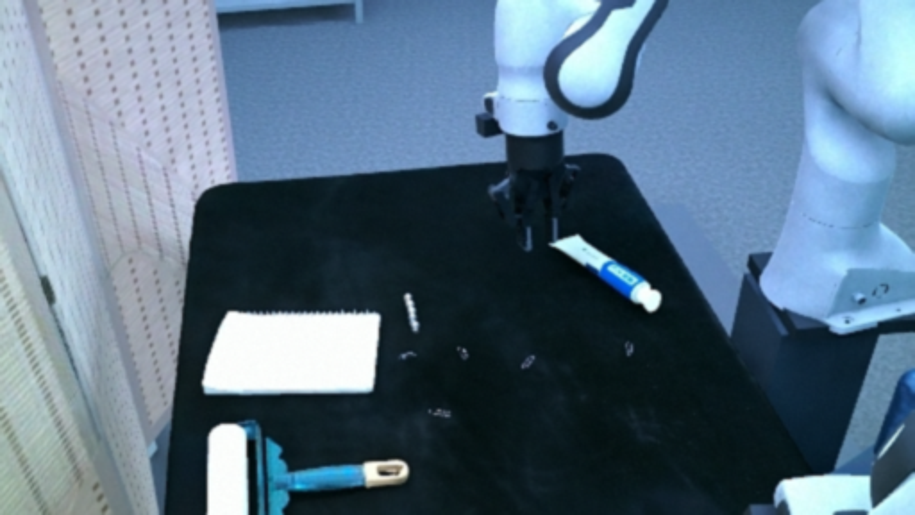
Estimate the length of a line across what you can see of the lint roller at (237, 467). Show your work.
Physical span ≈ 6.0 cm
Endpoints: (207, 467), (262, 467)
Apparent span = 262 - 207 = 55 px
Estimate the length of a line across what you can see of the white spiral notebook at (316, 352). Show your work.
Physical span ≈ 21.5 cm
Endpoints: (210, 352), (377, 352)
Apparent span = 377 - 210 = 167 px
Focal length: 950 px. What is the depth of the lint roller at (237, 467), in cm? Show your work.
Distance from the camera = focal length × physical span / apparent span = 950 × 6.0 / 55 = 103.6 cm
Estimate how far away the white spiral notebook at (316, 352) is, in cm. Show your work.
Distance from the camera = focal length × physical span / apparent span = 950 × 21.5 / 167 = 122.3 cm
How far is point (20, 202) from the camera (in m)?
1.145
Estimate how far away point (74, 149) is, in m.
1.642
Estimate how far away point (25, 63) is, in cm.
138.8
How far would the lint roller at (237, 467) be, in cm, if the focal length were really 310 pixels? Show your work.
Distance from the camera = focal length × physical span / apparent span = 310 × 6.0 / 55 = 33.8 cm
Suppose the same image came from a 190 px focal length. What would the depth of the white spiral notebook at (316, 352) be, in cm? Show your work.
Distance from the camera = focal length × physical span / apparent span = 190 × 21.5 / 167 = 24.5 cm
